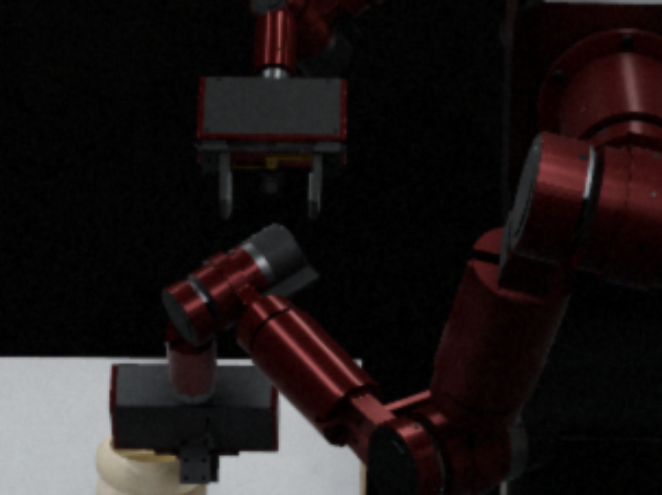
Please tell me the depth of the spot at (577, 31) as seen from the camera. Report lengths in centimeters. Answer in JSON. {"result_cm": 323}
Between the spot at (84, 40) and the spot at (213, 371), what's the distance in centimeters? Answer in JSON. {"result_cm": 126}
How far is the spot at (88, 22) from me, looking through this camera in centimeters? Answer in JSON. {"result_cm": 464}
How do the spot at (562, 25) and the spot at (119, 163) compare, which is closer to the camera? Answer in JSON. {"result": "spot at (562, 25)"}
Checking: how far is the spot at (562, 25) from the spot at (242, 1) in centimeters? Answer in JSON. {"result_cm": 145}
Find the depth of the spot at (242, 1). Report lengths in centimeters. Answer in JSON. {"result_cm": 465}
